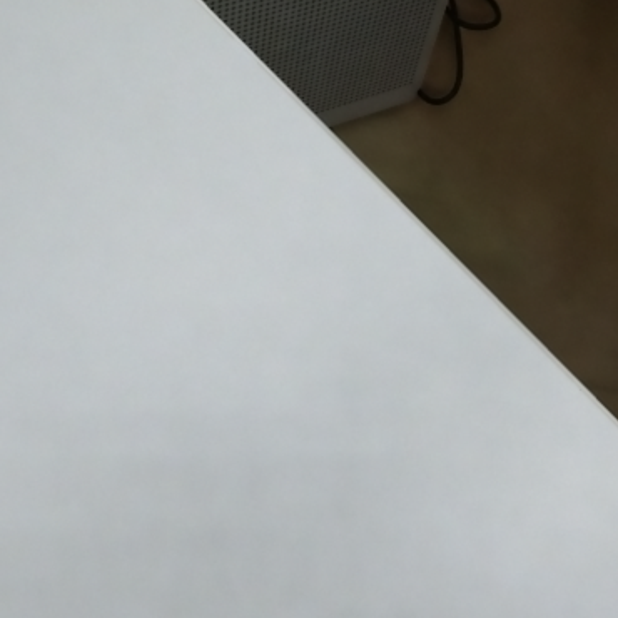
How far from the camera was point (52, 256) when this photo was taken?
0.359m

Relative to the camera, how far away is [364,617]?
0.320 metres

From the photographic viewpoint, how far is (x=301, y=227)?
37.4cm

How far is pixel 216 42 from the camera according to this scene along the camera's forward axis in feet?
1.321

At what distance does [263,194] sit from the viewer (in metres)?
0.378

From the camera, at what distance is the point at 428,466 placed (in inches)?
13.48

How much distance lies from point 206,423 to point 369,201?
3.68 inches

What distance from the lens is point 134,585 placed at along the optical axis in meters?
0.318

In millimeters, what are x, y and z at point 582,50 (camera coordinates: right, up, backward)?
(322, 304, -1372)

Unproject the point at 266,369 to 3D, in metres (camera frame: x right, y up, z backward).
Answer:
(-0.013, -0.018, -0.351)

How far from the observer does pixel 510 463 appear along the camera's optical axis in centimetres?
34.6

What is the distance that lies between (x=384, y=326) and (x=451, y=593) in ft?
0.278

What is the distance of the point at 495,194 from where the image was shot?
126.6cm

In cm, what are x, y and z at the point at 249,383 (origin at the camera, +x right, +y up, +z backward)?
(-1.7, -2.2, -34.8)
